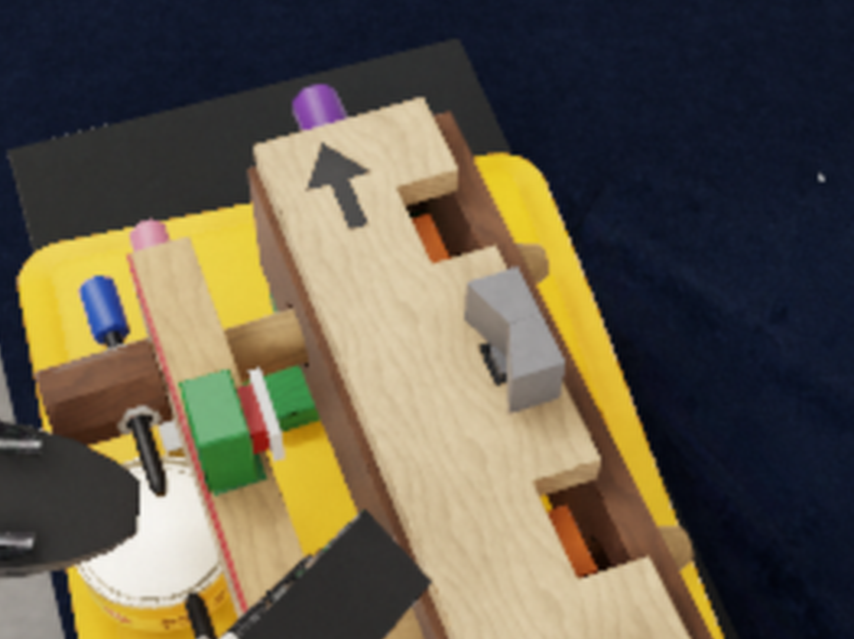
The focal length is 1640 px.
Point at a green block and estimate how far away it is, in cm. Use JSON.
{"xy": [228, 462], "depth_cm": 56.8}
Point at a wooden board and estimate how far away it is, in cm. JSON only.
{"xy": [394, 371], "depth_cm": 59.7}
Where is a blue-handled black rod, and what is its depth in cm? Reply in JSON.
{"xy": [105, 300], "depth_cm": 67.5}
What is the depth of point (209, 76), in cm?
105.4
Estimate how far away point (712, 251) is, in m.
0.965
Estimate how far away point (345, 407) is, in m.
0.607
